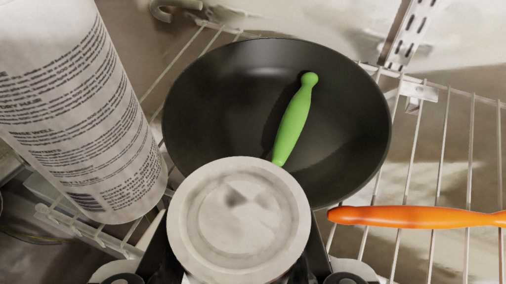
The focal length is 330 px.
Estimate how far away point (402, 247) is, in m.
0.742
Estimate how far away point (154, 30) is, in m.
0.532
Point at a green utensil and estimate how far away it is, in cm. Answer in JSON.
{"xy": [299, 102], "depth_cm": 30.9}
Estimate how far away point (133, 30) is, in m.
0.554
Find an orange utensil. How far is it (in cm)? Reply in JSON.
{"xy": [373, 215], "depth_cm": 26.1}
